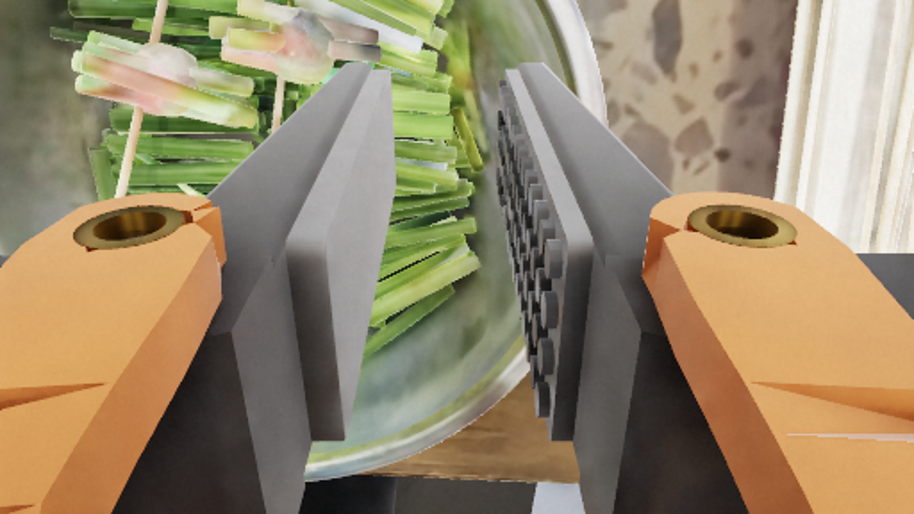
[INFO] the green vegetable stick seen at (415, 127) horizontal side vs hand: Left.
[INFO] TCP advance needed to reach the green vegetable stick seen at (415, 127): 0.124 meters.
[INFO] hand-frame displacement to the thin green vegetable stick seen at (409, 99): Left: 0.013 meters, down: 0.026 meters, forward: 0.125 meters.
